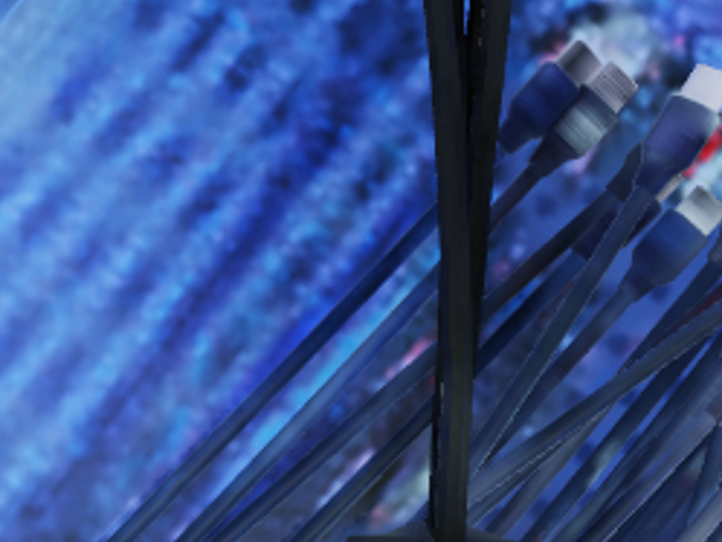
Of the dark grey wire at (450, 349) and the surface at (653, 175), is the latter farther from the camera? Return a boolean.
true
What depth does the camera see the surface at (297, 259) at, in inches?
approx. 11.5 in
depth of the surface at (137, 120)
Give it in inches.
approx. 11.6 in
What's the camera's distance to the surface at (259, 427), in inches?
approx. 11.4 in
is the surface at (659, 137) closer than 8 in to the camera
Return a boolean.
false
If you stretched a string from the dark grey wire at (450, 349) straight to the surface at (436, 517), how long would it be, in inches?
approx. 0.9 in
